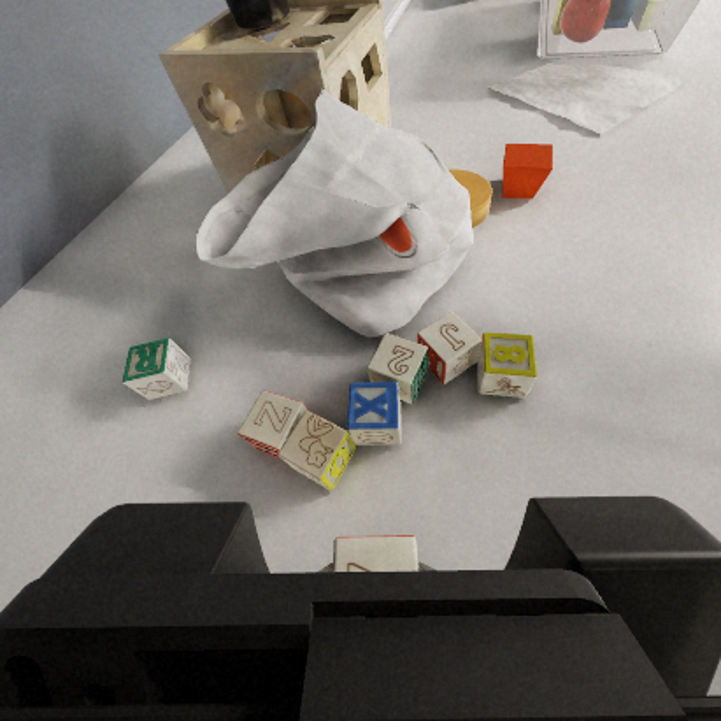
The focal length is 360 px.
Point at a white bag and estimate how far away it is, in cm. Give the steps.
Position in the image: (392, 195)
Endpoints: (254, 171), (454, 270)
Size in pixels = sqrt((454 - 254)^2 + (270 - 171)^2) = 223 px
True size ≈ 16.3 cm
Distance from the camera = focal length * true size / size in pixels = 360 * 16.3 / 223 = 26.3 cm
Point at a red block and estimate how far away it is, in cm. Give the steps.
Position in the image: (530, 162)
Endpoints: (526, 198), (529, 144)
Size in pixels = sqrt((529 - 526)^2 + (198 - 144)^2) = 54 px
True size ≈ 4.9 cm
Distance from the camera = focal length * true size / size in pixels = 360 * 4.9 / 54 = 32.7 cm
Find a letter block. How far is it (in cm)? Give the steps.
Position in the image: (462, 353)
Endpoints: (434, 323), (466, 370)
Size in pixels = sqrt((466 - 434)^2 + (370 - 323)^2) = 57 px
True size ≈ 3.9 cm
Distance from the camera = focal length * true size / size in pixels = 360 * 3.9 / 57 = 24.6 cm
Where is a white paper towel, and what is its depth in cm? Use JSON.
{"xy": [604, 92], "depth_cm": 42.7}
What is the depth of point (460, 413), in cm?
23.4
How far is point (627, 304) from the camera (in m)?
0.264
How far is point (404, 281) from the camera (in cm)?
26.8
